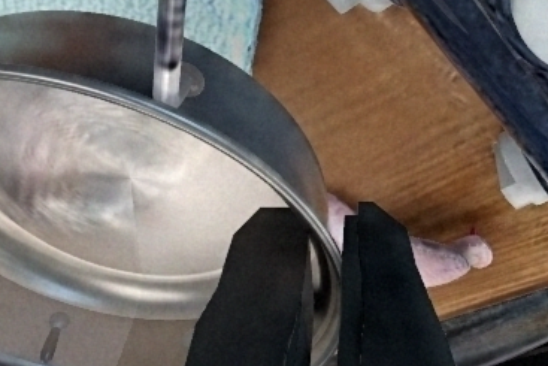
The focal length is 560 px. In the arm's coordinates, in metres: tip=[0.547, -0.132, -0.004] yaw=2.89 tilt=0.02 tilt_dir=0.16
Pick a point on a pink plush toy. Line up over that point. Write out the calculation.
Pink plush toy: pixel (436, 262)
Spot straight below the gripper: (340, 23)
Error right in the picture ≈ 0.038 m
Error up in the picture ≈ -0.096 m
Picture right, in the arm's axes = (cos(yaw), sin(yaw)) = (cos(2.89), sin(2.89)) = (-0.969, 0.249)
Picture up, in the arm's axes = (-sin(yaw), cos(yaw)) = (-0.249, -0.969)
Move = error right × picture right + error up × picture up = 0.038 × (-0.969, 0.249) + (-0.096) × (-0.249, -0.969) = (-0.013, 0.102) m
New position = tip + move = (0.547, -0.132) + (-0.013, 0.102) = (0.534, -0.030) m
Distance to move = √((-0.013)² + 0.102²) = 0.103 m
Lined up before the move (within 0.02 m)? 0.103 ≥ 0.02, so no
